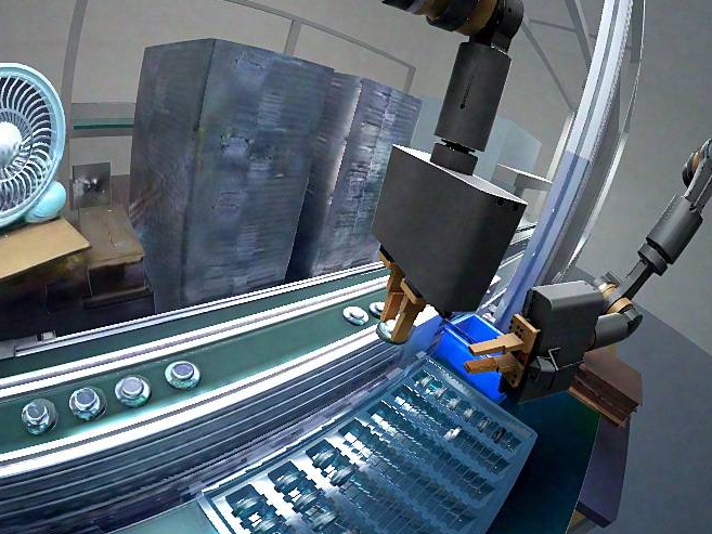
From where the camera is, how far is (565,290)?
319 mm

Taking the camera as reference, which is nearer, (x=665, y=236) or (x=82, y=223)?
(x=665, y=236)

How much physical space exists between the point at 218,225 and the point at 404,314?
32.1cm

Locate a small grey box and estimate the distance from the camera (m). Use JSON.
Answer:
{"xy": [89, 167], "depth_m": 0.483}

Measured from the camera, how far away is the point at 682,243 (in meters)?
0.327

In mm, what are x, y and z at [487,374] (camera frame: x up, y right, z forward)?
(-165, 201, 480)

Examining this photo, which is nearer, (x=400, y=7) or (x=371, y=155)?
(x=400, y=7)

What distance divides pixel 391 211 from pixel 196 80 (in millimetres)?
305

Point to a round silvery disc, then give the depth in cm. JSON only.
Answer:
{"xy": [37, 411], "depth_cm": 16.1}

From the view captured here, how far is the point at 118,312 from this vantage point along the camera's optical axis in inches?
18.05

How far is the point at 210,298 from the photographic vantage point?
1.746 feet

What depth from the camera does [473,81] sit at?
0.673 feet

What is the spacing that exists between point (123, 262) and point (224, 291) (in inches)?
7.13

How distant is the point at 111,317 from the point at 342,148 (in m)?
0.487

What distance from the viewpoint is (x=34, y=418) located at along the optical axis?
15.5 cm

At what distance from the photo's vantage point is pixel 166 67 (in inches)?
16.50

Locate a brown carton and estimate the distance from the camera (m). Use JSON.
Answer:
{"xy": [124, 269], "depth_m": 0.446}

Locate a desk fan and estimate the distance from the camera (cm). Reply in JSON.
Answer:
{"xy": [0, 127], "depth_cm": 24.1}

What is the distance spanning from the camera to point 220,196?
1.477 ft

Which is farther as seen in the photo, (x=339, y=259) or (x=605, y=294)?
(x=339, y=259)

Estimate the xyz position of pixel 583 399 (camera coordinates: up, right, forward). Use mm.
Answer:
(-413, 705, 839)
